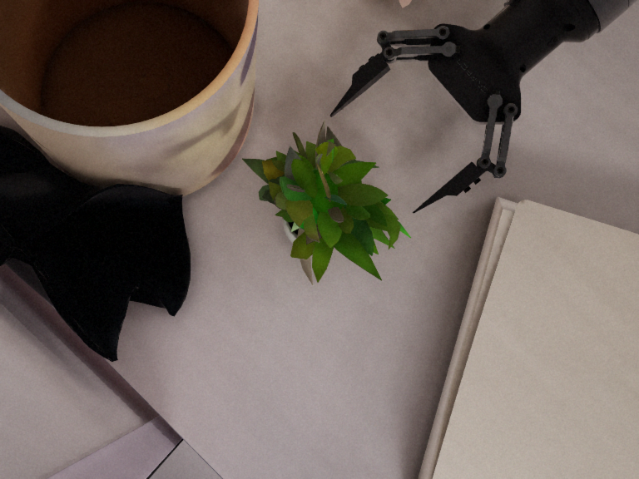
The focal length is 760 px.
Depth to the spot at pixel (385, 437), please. 60.6 centimeters
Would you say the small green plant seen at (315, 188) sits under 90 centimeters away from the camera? yes
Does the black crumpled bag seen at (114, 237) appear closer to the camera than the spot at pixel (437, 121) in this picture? yes
